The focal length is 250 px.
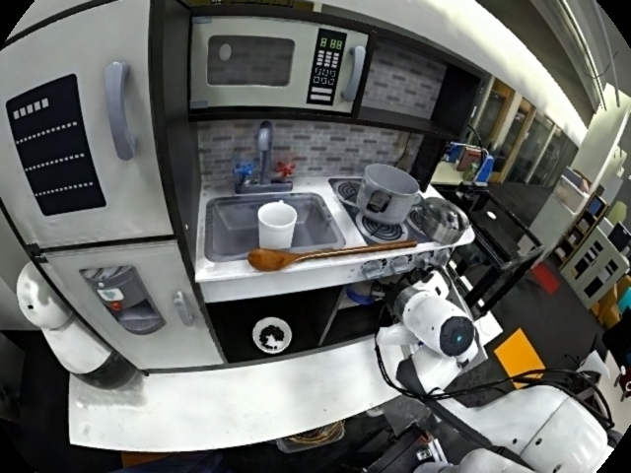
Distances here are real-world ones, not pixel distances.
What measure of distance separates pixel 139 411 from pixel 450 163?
63.69 inches

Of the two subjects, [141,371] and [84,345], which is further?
[141,371]

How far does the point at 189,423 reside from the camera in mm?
545

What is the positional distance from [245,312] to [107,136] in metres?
0.707

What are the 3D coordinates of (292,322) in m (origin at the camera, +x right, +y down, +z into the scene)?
(-0.076, 0.284, 0.799)

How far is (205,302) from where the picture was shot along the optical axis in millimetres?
428

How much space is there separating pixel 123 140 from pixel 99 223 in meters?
0.145

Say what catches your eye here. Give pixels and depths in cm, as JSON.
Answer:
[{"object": "microwave door", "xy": [330, 57], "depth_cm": 33.4}, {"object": "toy fridge door", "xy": [173, 326], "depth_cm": 44.4}, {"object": "white cup", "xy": [278, 231], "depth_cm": 43.5}, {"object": "steel pot", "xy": [433, 232], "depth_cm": 50.0}, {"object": "grey pot", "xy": [375, 201], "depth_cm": 43.9}, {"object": "brown spoon", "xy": [270, 257], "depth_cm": 40.3}]

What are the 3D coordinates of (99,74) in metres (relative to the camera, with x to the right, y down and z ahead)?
(-0.204, -0.153, 0.140)

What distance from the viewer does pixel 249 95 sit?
345mm

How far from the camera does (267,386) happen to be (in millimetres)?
692

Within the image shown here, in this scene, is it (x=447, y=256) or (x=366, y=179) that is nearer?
(x=366, y=179)

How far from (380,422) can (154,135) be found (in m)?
1.836

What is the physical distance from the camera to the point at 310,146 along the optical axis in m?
0.569

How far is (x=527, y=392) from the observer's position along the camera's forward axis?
0.211 m

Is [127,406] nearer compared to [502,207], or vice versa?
[127,406]

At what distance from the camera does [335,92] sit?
381 mm

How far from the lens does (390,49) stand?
440 millimetres
